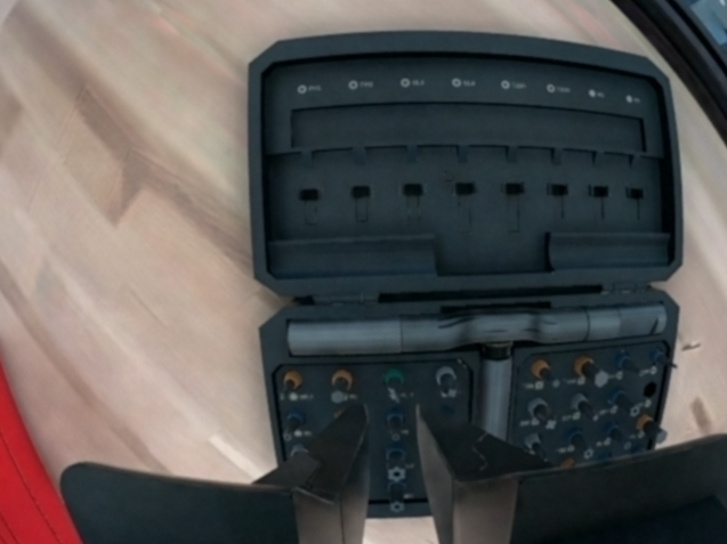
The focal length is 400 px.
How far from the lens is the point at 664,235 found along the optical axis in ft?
0.405

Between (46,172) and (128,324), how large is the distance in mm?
90

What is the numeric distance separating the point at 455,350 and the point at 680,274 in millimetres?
115

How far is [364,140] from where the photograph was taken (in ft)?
0.431

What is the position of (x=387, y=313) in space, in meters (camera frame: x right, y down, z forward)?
(0.008, 0.013, 0.129)

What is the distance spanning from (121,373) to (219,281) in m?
0.071

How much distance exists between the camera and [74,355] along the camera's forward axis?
158 mm

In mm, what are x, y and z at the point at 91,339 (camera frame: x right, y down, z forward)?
(-129, 31, 156)

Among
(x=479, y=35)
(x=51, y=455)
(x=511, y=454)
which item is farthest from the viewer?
(x=51, y=455)

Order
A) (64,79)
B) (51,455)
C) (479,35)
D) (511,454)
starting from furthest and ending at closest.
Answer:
(51,455), (64,79), (479,35), (511,454)

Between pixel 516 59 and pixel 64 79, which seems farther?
pixel 64 79

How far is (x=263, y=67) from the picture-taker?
12.2cm

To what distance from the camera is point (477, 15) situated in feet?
0.435

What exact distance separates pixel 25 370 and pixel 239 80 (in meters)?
0.193

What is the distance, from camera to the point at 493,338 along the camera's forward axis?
0.122 metres

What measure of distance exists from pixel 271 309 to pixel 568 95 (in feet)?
0.456

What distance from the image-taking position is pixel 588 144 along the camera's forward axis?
0.127 m

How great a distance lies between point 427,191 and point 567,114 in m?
0.062

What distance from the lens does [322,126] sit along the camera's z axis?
5.18 inches

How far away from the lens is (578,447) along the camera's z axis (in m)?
0.123

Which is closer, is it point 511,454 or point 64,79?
point 511,454

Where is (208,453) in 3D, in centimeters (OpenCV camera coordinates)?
(-7.2, 8.2, 15.9)

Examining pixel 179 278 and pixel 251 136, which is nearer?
pixel 251 136
